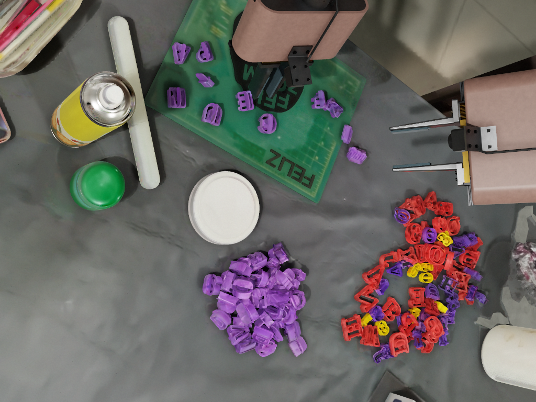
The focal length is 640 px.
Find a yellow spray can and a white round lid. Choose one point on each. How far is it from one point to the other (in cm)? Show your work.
Yellow spray can: pixel (84, 107), depth ~ 64.1 cm
White round lid: pixel (212, 207), depth ~ 86.2 cm
Difference in the image plane ~ 14.9 cm
Depth difference = 86.2 - 64.1 = 22.1 cm
Distance = sqrt(difference in the image plane**2 + depth difference**2) = sqrt(14.9**2 + 22.1**2) = 26.7 cm
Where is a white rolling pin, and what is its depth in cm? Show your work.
Pixel: (124, 49)
Edges: (116, 16), (151, 188)
Apparent span = sqrt((151 - 116)**2 + (188 - 16)**2) = 176 px
Actual span ~ 22.1 cm
Distance from the camera = focal length * actual span / apparent span = 640 * 22.1 / 176 = 80.4 cm
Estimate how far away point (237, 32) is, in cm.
73.4
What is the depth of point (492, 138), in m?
0.704
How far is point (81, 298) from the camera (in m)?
0.791
